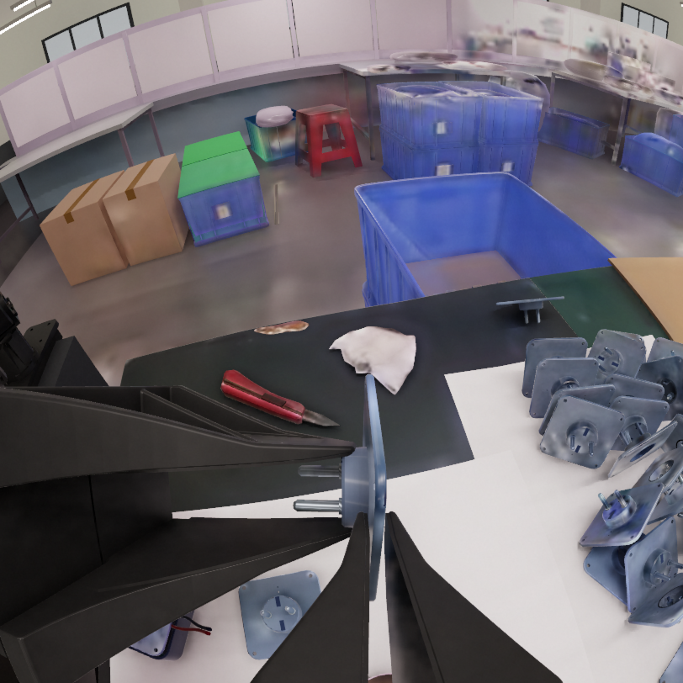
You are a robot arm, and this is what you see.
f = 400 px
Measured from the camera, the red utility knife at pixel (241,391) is 40.3 centimeters away.
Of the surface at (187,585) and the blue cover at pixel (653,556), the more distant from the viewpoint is the blue cover at pixel (653,556).
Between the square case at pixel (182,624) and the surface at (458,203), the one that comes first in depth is the square case at pixel (182,624).
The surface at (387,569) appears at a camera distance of 10.3 centimeters.
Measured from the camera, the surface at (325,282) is 179.7 centimeters away.
